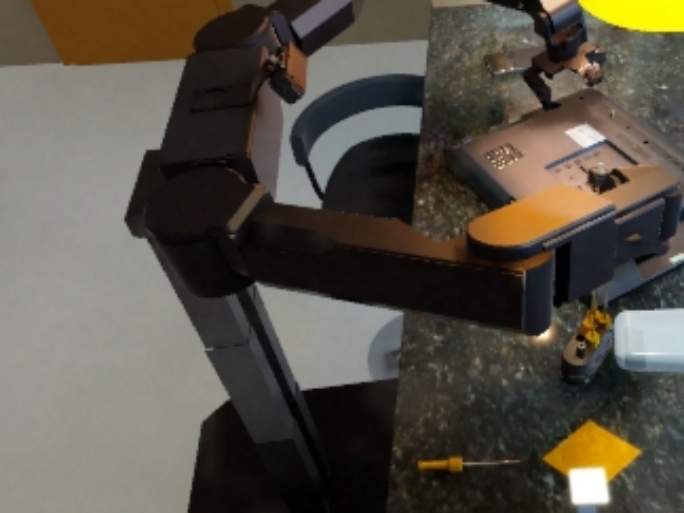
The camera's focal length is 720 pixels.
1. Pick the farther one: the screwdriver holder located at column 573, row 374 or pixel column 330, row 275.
It would be the screwdriver holder located at column 573, row 374.
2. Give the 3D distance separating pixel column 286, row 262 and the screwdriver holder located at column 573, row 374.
They're about 41.2 centimeters apart.
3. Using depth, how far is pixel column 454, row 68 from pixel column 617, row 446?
approx 94.3 centimeters
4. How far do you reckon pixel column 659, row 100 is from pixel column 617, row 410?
Approximately 72.8 centimeters.
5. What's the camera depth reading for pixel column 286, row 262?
The camera is 80.0 centimeters from pixel column 286, row 262.
